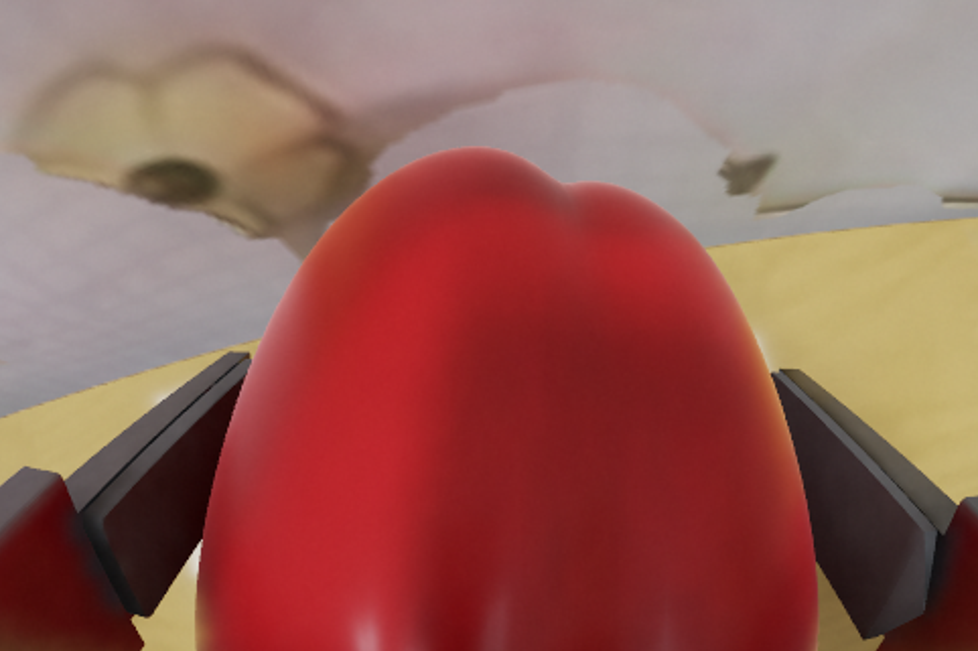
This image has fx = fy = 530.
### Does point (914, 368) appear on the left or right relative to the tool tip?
right

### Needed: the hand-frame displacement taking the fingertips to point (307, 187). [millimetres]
left 35, up 33, forward 16

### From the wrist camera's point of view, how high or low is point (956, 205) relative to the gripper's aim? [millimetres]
up 38

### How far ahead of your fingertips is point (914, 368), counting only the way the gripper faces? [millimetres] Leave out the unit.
31

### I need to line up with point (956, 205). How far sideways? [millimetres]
right 149

